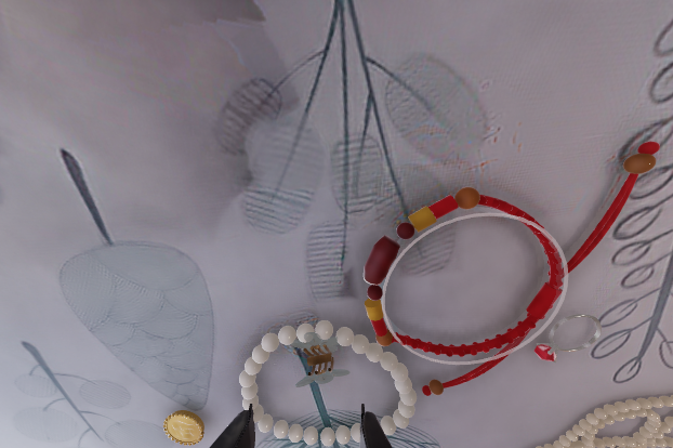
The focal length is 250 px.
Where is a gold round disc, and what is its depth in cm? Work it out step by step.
Pixel: (179, 424)
Edge pixels: (164, 427), (204, 427)
Apparent size = 204 - 164 = 40 px
Actual size ≈ 2.0 cm
Depth = focal length · actual size / apparent size = 250 · 2.0 / 40 = 12.5 cm
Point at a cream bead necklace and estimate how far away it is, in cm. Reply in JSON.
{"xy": [655, 430], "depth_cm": 10.9}
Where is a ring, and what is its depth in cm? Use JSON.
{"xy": [546, 355], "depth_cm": 9.3}
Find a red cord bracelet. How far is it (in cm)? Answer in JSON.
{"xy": [449, 209], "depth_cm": 7.1}
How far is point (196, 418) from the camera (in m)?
0.119
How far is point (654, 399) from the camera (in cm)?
10.5
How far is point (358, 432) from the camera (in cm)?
11.6
